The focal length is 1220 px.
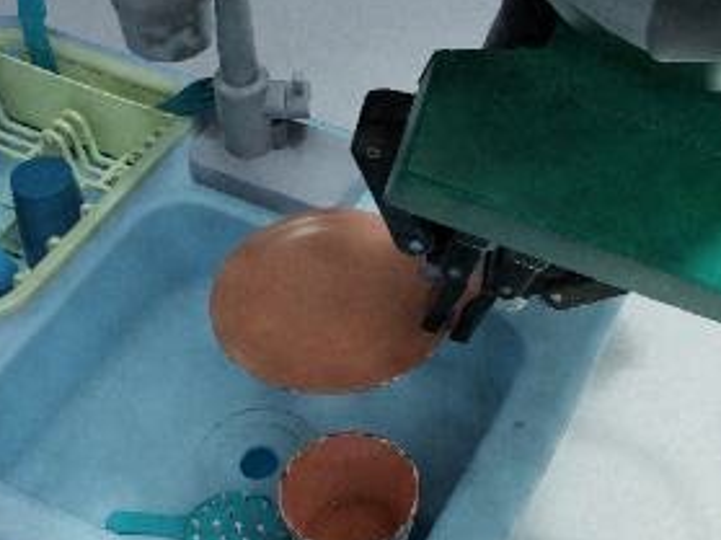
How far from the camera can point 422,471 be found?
22.07 inches

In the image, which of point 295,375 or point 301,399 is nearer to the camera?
point 295,375

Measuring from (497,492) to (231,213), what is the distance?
199mm

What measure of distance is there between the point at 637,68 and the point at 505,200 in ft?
0.21

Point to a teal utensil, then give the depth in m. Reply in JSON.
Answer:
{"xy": [228, 530], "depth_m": 0.538}

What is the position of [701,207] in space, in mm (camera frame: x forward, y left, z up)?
(296, -85, 15)

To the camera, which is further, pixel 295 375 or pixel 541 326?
pixel 541 326

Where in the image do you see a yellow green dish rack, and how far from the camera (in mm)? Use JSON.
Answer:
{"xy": [107, 91], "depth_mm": 673}

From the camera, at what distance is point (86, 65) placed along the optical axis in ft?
2.19

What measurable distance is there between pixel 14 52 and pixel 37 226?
123 millimetres

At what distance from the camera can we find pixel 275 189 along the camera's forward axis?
58.3cm

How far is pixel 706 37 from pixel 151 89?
0.48 meters

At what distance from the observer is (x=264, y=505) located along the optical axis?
0.54 metres

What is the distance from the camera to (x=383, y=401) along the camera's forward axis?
1.930ft

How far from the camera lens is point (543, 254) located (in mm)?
302

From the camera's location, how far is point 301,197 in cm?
57.9

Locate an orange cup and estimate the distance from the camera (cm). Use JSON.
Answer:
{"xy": [334, 505], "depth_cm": 54.8}

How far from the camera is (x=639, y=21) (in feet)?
0.68

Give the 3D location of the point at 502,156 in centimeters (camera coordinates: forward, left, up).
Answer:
(29.0, -3.4, 2.7)
